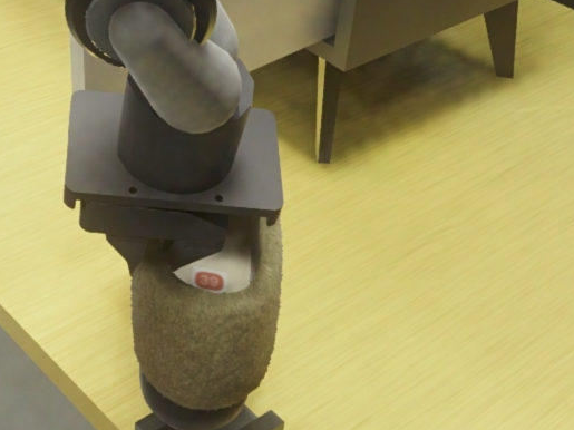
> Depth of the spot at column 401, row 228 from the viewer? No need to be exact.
around 82 cm
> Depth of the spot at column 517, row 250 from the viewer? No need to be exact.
around 82 cm
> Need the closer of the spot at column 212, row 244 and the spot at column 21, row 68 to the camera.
the spot at column 212, row 244
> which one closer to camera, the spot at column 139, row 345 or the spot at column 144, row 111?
the spot at column 144, row 111
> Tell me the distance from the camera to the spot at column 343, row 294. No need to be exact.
around 75 cm
